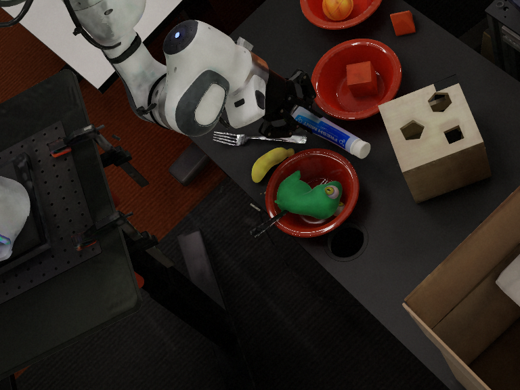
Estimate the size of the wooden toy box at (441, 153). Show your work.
Real size ≈ 19.3 cm
Edges: (416, 90), (455, 189)
Size in the image = √((455 - 416)² + (189 - 90)²) = 106 px
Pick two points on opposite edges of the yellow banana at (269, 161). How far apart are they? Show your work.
Real size ≈ 8.3 cm
Edges: (251, 175), (285, 149)
Size in the image = √((285 - 251)² + (175 - 149)²) = 43 px
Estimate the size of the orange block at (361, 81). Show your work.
Real size ≈ 6.4 cm
Edges: (359, 63), (364, 96)
Size in the image = √((364 - 359)² + (96 - 63)²) = 33 px
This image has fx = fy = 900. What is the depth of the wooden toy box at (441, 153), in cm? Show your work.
Distance from the camera = focal length · real size / size in the image = 900 · 19.3 / 106 = 163.9 cm
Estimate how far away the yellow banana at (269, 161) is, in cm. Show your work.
Distance from the camera = focal length · real size / size in the image = 900 · 8.3 / 43 = 173.7 cm
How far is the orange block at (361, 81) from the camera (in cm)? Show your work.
Distance from the camera = focal length · real size / size in the image = 900 · 6.4 / 33 = 174.5 cm
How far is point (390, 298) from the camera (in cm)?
157.4
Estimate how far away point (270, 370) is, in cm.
235.8
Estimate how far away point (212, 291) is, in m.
2.468
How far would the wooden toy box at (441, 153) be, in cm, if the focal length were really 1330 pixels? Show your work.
Distance from the camera = focal length · real size / size in the image = 1330 · 19.3 / 106 = 242.2 cm
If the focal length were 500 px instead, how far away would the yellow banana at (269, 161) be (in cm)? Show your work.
Distance from the camera = focal length · real size / size in the image = 500 · 8.3 / 43 = 96.5 cm
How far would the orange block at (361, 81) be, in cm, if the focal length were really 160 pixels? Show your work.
Distance from the camera = focal length · real size / size in the image = 160 · 6.4 / 33 = 31.0 cm
